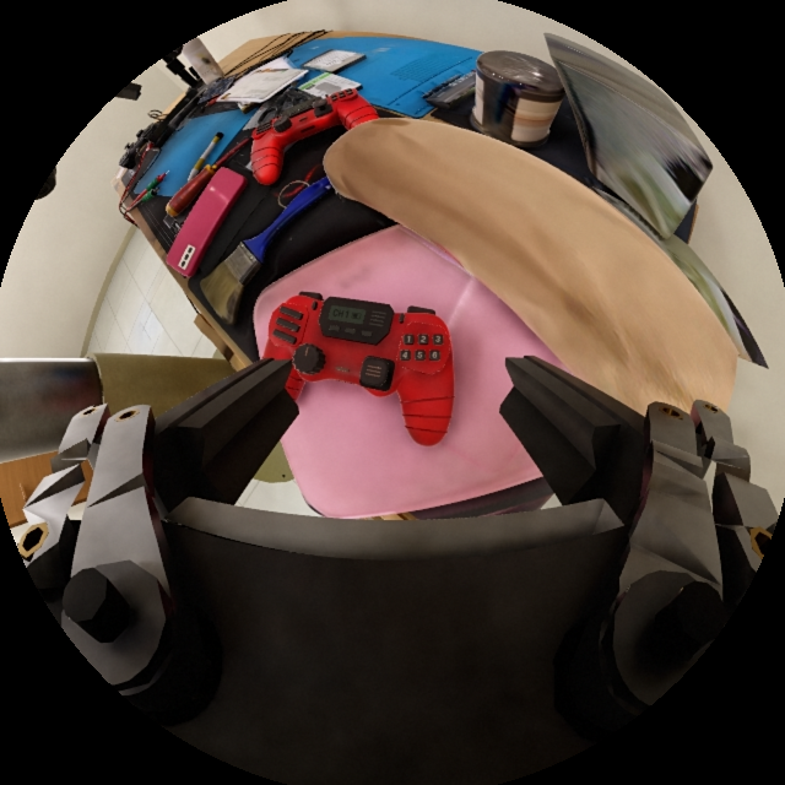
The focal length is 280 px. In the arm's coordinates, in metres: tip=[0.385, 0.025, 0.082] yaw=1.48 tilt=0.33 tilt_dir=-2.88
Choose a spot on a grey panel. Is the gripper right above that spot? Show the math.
Grey panel: at (602, 157)
Going straight down, the gripper lands at: (413, 375)
Gap right in the picture ≈ 0.204 m
Gap up in the picture ≈ 0.230 m
Picture right, in the arm's axes = (cos(yaw), sin(yaw)) = (cos(1.48), sin(1.48)) = (0.091, 0.996)
Picture up, in the arm's axes = (-sin(yaw), cos(yaw)) = (-0.996, 0.091)
Move = gap right × picture right + gap up × picture up = 0.204 × (0.091, 0.996) + 0.230 × (-0.996, 0.091) = (-0.211, 0.224) m
Goal = tip + move = (0.385, 0.025) + (-0.211, 0.224) = (0.174, 0.249) m
Length of the move = √((-0.211)² + 0.224²) = 0.308 m
Lined up (within 0.02 m)? 0.308 ≥ 0.02, so no
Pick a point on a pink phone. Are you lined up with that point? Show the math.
Pink phone: at (229, 188)
Going straight down, the gripper lands at: (413, 375)
Gap right in the picture ≈ -0.235 m
Gap up in the picture ≈ 0.253 m
Picture right, in the arm's axes = (cos(yaw), sin(yaw)) = (cos(1.48), sin(1.48)) = (0.091, 0.996)
Picture up, in the arm's axes = (-sin(yaw), cos(yaw)) = (-0.996, 0.091)
Move = gap right × picture right + gap up × picture up = -0.235 × (0.091, 0.996) + 0.253 × (-0.996, 0.091) = (-0.273, -0.211) m
Goal = tip + move = (0.385, 0.025) + (-0.273, -0.211) = (0.112, -0.186) m
Length of the move = √((-0.273)² + (-0.211)²) = 0.345 m
Lined up (within 0.02 m)? 0.345 ≥ 0.02, so no
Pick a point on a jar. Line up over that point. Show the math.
Jar: at (528, 106)
Going straight down, the gripper lands at: (413, 375)
Gap right in the picture ≈ 0.122 m
Gap up in the picture ≈ 0.269 m
Picture right, in the arm's axes = (cos(yaw), sin(yaw)) = (cos(1.48), sin(1.48)) = (0.091, 0.996)
Picture up, in the arm's axes = (-sin(yaw), cos(yaw)) = (-0.996, 0.091)
Move = gap right × picture right + gap up × picture up = 0.122 × (0.091, 0.996) + 0.269 × (-0.996, 0.091) = (-0.257, 0.146) m
Goal = tip + move = (0.385, 0.025) + (-0.257, 0.146) = (0.128, 0.171) m
Length of the move = √((-0.257)² + 0.146²) = 0.296 m
Lined up before the move (within 0.02 m)? 0.296 ≥ 0.02, so no
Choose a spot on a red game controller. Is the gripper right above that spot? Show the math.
Red game controller: at (299, 335)
Going straight down, the gripper lands at: (413, 375)
Gap right in the picture ≈ -0.083 m
Gap up in the picture ≈ 0.031 m
Picture right, in the arm's axes = (cos(yaw), sin(yaw)) = (cos(1.48), sin(1.48)) = (0.091, 0.996)
Picture up, in the arm's axes = (-sin(yaw), cos(yaw)) = (-0.996, 0.091)
Move = gap right × picture right + gap up × picture up = -0.083 × (0.091, 0.996) + 0.031 × (-0.996, 0.091) = (-0.038, -0.080) m
Goal = tip + move = (0.385, 0.025) + (-0.038, -0.080) = (0.347, -0.055) m
Length of the move = √((-0.038)² + (-0.080)²) = 0.089 m
Lined up (within 0.02 m)? 0.089 ≥ 0.02, so no
